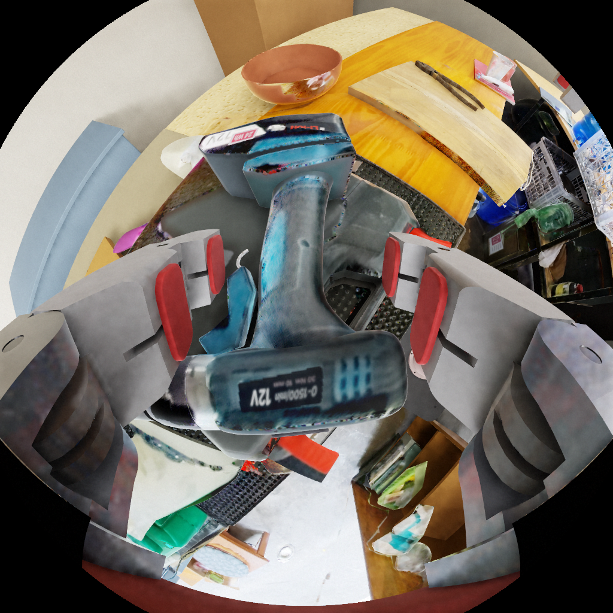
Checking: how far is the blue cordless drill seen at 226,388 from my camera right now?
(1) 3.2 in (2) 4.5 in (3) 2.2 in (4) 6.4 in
2

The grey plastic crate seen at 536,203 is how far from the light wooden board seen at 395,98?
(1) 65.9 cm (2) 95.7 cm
2

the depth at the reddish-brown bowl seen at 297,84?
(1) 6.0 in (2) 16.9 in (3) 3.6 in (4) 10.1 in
4

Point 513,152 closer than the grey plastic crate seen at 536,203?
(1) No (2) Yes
2

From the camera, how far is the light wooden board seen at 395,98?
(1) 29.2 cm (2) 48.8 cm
1

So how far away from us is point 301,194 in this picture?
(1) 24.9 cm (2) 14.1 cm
2

